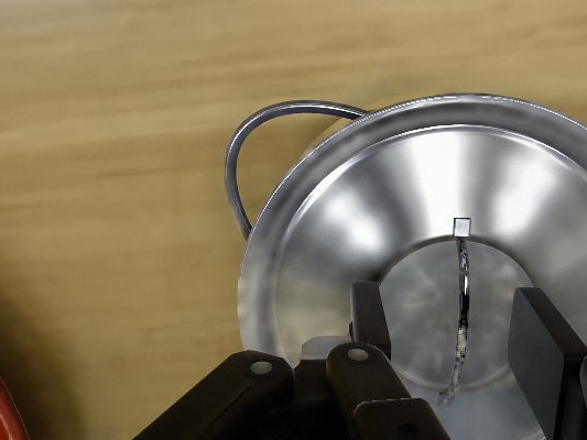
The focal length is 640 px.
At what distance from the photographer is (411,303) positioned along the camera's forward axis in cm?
18.3

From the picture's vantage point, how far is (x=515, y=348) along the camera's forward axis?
0.529 feet

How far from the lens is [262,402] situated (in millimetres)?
110

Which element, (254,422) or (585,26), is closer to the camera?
(254,422)

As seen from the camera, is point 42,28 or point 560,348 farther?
point 42,28

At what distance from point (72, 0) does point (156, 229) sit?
85 mm

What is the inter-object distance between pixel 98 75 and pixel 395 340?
0.14 m

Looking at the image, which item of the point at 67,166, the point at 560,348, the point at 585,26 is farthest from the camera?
the point at 67,166

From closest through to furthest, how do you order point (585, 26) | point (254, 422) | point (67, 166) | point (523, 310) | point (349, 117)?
point (254, 422) < point (523, 310) < point (349, 117) < point (585, 26) < point (67, 166)

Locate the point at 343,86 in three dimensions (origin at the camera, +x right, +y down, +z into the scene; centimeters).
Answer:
(1.7, -4.6, 22.1)

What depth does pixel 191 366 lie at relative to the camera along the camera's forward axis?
0.845 ft

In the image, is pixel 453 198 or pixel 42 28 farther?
pixel 42 28

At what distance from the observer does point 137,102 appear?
0.23m

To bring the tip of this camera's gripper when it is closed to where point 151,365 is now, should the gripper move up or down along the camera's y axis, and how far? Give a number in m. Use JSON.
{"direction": "down", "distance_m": 0.033}

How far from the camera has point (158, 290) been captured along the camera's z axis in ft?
0.81

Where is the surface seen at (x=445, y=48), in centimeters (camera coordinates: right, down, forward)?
(5.1, -5.8, 21.5)

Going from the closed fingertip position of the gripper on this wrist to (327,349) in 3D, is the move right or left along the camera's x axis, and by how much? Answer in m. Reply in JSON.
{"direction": "left", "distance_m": 0.032}

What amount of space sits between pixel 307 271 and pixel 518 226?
0.190ft

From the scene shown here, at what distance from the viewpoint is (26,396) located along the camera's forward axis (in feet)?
0.88

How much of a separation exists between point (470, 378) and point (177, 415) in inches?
4.17

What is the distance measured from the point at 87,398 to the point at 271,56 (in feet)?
0.52

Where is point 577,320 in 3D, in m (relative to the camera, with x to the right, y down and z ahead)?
(0.079, 0.028, 0.177)

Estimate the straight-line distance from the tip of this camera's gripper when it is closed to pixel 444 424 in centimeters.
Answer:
4.2

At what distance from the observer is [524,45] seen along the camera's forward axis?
0.699ft

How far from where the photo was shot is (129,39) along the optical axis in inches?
8.68

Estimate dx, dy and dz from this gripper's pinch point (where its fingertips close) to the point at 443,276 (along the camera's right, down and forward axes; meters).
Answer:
(0.003, -0.009, 0.012)

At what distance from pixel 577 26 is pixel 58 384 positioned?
0.24 metres
